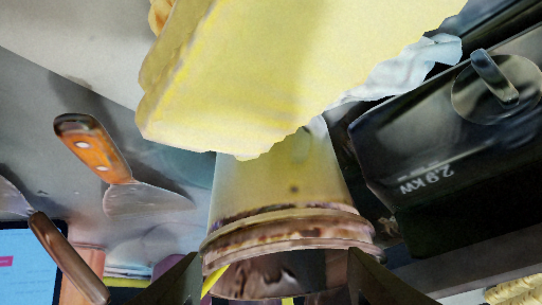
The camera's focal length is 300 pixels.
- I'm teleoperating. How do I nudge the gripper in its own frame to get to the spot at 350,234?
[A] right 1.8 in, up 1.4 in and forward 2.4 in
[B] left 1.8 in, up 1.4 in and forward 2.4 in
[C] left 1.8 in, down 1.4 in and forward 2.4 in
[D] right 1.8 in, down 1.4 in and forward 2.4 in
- [D] right 1.8 in, down 1.4 in and forward 2.4 in
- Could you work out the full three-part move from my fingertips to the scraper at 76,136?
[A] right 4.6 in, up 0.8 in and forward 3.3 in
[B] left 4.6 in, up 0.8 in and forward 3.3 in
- [B] left 4.6 in, up 0.8 in and forward 3.3 in
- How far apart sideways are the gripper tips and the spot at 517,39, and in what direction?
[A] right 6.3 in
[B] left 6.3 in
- [A] right 6.3 in
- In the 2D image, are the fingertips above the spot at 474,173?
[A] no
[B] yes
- [A] no
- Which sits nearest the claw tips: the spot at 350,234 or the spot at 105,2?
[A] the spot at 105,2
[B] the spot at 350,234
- [B] the spot at 350,234
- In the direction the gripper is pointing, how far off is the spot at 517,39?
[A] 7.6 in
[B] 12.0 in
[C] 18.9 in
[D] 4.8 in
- [D] 4.8 in
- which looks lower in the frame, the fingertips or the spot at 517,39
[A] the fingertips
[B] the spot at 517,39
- [A] the fingertips
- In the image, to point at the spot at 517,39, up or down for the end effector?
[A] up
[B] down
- [A] up
